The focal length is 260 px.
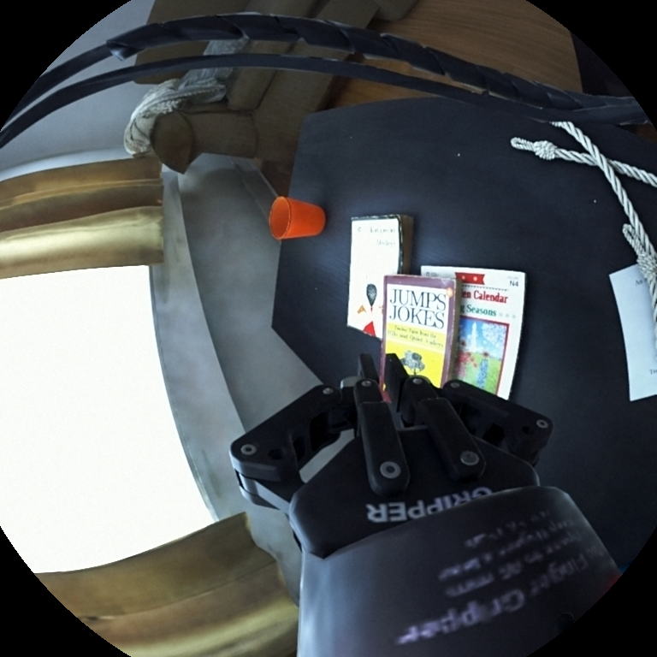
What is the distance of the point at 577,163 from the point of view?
13.9 cm

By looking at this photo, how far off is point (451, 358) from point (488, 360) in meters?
0.045

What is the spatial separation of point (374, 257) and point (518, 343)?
0.742 feet

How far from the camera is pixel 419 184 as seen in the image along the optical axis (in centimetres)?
30.0

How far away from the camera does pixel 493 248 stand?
245 mm

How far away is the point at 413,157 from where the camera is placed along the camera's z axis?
29.5 centimetres

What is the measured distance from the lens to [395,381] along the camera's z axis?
0.453 feet

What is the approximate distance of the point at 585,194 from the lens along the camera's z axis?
145mm

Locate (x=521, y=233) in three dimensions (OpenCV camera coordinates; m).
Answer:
(0.203, -0.101, 0.214)

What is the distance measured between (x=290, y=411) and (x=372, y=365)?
6.0 cm

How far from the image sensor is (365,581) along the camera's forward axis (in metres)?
0.028

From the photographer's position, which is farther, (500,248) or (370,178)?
(370,178)

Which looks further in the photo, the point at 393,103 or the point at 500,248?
the point at 393,103

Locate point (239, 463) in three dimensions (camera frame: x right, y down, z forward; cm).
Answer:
(-2.9, 4.4, 7.5)

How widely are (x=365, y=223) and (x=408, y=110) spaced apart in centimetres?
19.1

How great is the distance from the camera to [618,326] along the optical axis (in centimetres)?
14.2

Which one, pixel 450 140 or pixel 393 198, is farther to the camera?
pixel 393 198
